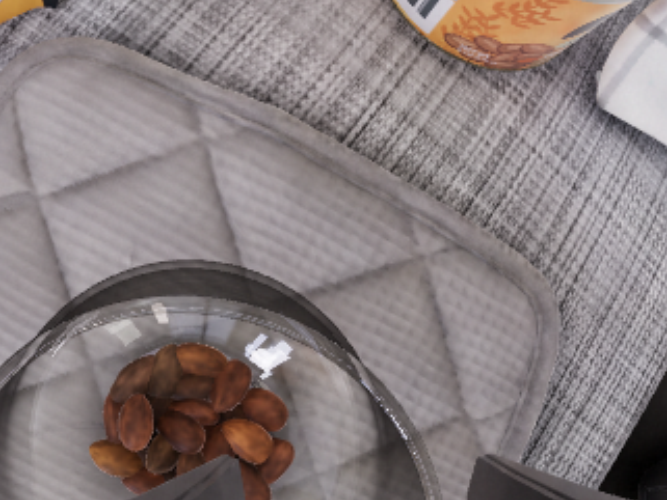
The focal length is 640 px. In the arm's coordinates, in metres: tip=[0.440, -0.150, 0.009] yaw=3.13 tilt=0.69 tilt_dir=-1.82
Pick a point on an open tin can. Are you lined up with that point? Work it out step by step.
Open tin can: pixel (483, 30)
Going straight down, the gripper lands at: (291, 410)
Offset right in the picture ≈ 0.060 m
Offset up in the picture ≈ 0.118 m
Picture right, in the arm's axes = (cos(yaw), sin(yaw)) = (cos(3.13), sin(3.13)) = (-1.000, 0.012)
Picture up, in the arm's axes = (-sin(yaw), cos(yaw)) = (-0.012, -1.000)
Move = offset right · picture right + offset up · picture up = 0.060 · (-1.000, 0.012) + 0.118 · (-0.012, -1.000) = (-0.061, -0.117) m
Target = tip + move = (0.440, -0.150) + (-0.061, -0.117) = (0.379, -0.267) m
Distance to move = √((-0.061)² + (-0.117)²) = 0.132 m
Lined up (within 0.02 m)? 0.132 ≥ 0.02, so no
